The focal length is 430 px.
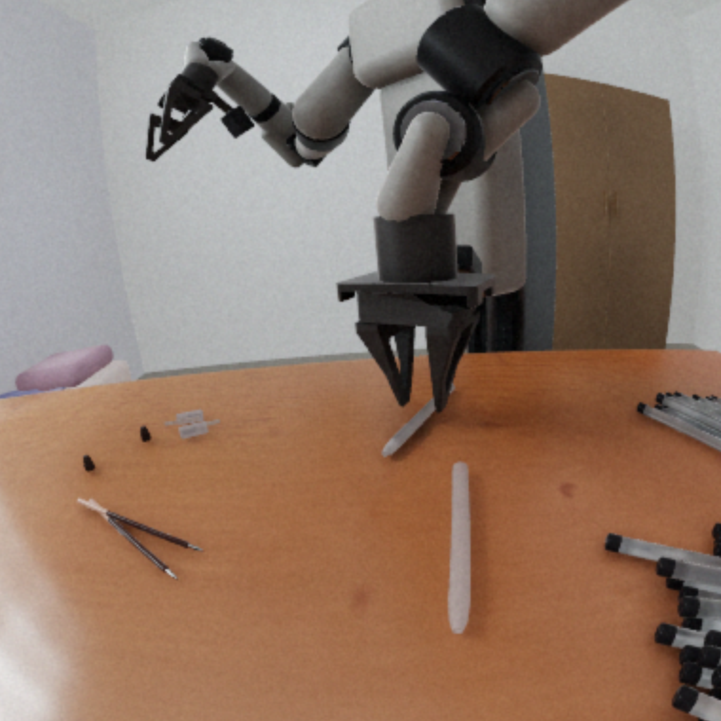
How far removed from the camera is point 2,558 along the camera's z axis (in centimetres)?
18.9

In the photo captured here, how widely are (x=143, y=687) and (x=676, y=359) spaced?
2.000ft

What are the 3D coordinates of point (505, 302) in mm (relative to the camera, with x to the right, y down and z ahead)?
(204, -85, 584)

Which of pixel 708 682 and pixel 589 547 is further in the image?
pixel 589 547

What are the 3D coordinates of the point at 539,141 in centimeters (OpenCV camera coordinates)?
(25.7, -31.9, 53.3)

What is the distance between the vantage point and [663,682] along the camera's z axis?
0.11 m

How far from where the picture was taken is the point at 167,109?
45.6cm

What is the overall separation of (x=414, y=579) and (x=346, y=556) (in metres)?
0.04

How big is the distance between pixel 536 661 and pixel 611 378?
347 mm

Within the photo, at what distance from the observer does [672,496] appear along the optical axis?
8.56 inches

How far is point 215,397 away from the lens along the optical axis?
1.385 ft

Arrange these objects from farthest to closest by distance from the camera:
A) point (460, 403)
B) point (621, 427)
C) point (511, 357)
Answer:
point (511, 357) → point (460, 403) → point (621, 427)

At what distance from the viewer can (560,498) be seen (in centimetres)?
23.2

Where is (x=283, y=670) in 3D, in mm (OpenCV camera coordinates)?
(-29, 122, 137)

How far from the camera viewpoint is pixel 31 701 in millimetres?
103

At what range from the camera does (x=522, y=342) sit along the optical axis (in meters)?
0.59

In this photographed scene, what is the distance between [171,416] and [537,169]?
1.846 ft

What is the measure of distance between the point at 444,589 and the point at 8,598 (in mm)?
243

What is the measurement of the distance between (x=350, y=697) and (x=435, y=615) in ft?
0.18

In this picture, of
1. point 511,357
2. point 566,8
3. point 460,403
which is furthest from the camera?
point 511,357

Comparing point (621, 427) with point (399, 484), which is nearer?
point (399, 484)

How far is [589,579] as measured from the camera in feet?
0.56
